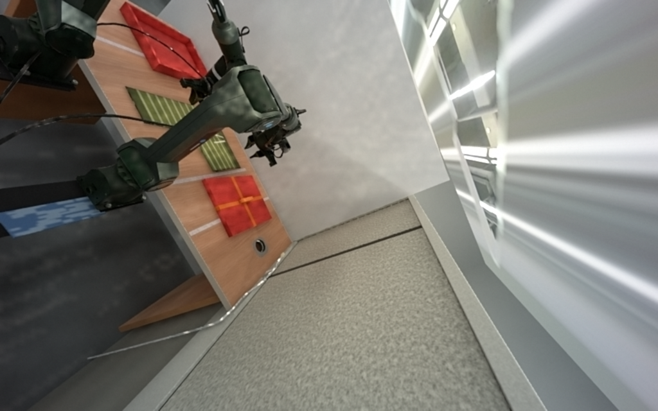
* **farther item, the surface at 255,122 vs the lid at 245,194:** The lid at 245,194
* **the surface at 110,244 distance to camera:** 100 centimetres
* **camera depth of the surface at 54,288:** 80 centimetres
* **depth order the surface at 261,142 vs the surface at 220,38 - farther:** The surface at 261,142
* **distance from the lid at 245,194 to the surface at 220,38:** 50 centimetres
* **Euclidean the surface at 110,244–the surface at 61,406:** 64 centimetres
